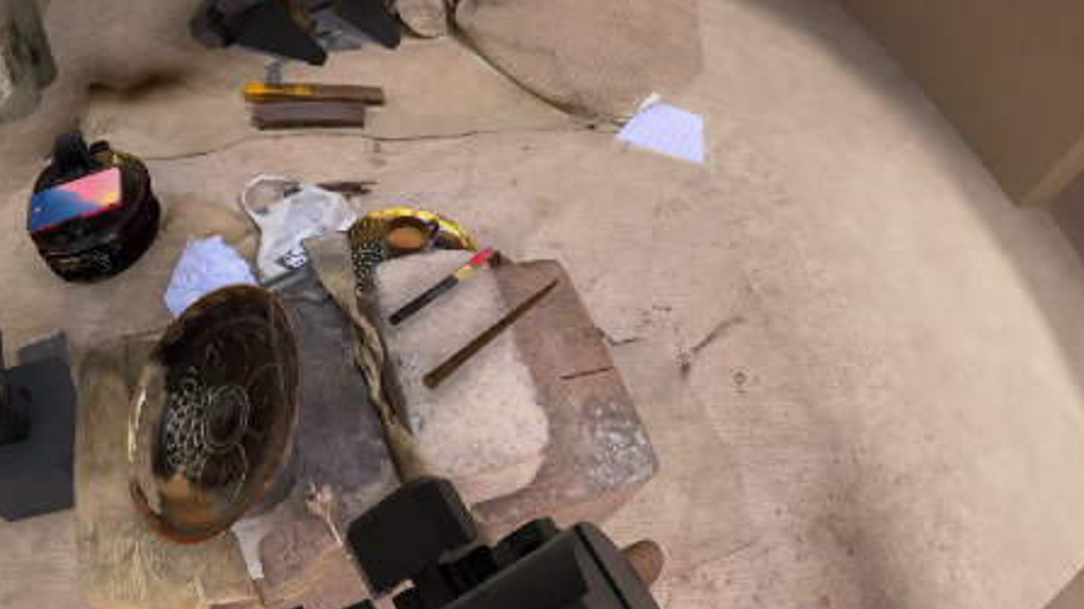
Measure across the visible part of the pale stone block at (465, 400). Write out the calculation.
True size ≈ 21.4 cm
Edges: (411, 255), (501, 496)
Apparent size = sqrt((501 - 411)^2 + (496 - 255)^2) = 257 px
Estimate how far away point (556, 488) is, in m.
0.531
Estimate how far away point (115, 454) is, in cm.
45.0
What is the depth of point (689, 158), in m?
1.236
